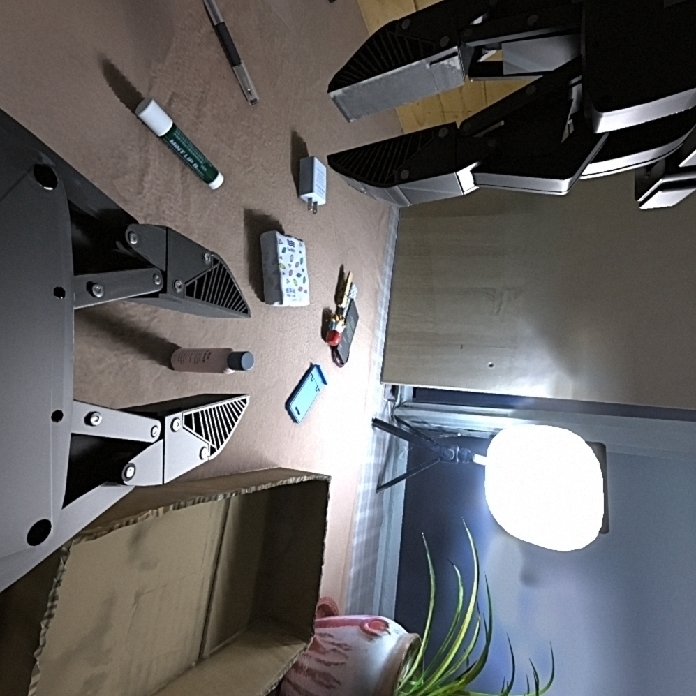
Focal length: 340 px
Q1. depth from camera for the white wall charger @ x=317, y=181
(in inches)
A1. 18 inches

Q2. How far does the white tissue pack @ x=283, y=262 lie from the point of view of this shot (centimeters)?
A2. 39 centimeters

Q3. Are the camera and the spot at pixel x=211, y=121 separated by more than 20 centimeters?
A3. yes

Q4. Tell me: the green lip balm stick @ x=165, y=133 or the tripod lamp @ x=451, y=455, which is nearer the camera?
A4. the green lip balm stick

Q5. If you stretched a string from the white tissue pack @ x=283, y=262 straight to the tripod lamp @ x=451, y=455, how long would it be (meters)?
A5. 0.46 meters

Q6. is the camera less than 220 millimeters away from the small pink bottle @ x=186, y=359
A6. no

